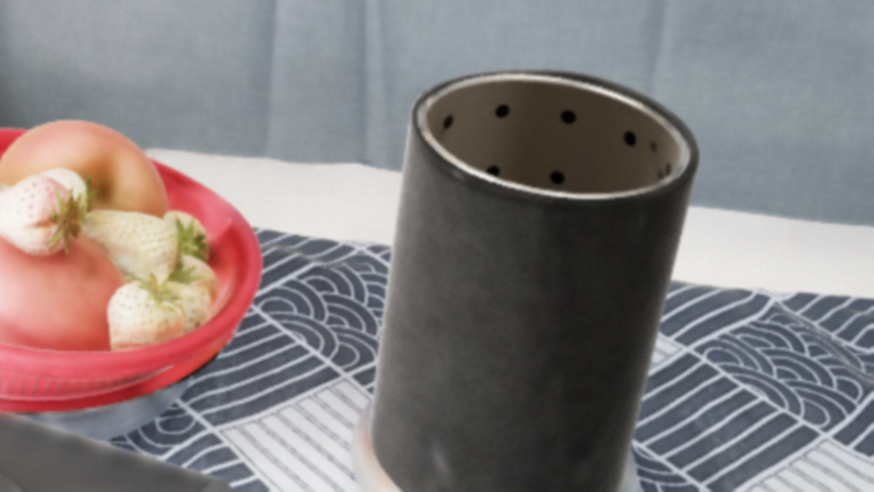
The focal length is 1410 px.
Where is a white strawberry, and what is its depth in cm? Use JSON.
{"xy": [126, 237], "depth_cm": 59.5}
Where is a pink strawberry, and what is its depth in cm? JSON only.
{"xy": [27, 222], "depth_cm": 55.6}
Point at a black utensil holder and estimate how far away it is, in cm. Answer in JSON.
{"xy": [583, 269], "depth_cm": 49.9}
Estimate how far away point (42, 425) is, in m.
0.274
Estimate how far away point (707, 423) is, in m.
0.645
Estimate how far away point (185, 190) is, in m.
0.670
